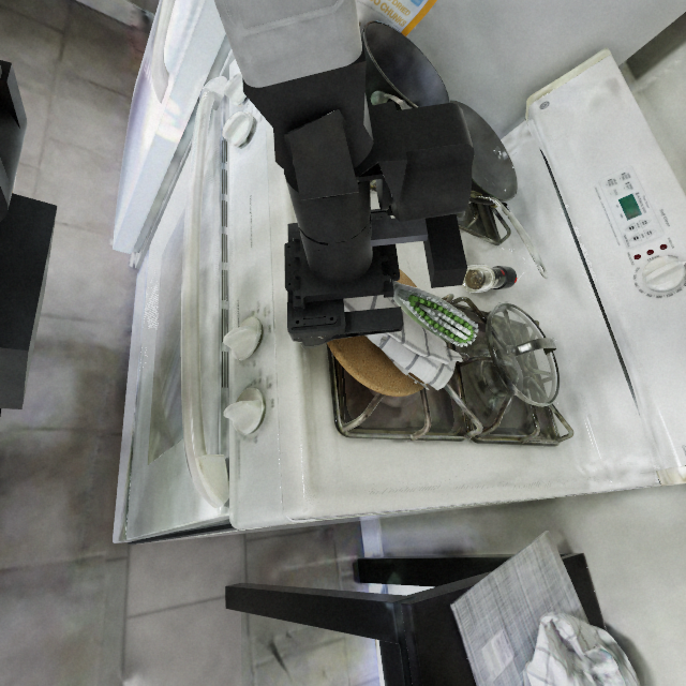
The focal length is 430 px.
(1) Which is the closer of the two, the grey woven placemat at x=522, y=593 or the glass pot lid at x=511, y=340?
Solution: glass pot lid
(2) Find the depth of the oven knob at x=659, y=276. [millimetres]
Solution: 647
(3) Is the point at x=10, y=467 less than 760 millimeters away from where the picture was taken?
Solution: Nope
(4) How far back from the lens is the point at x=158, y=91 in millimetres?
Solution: 860
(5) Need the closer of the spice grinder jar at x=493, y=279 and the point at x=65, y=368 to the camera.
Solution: spice grinder jar at x=493, y=279
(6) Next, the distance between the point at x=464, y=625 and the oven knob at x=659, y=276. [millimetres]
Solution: 602
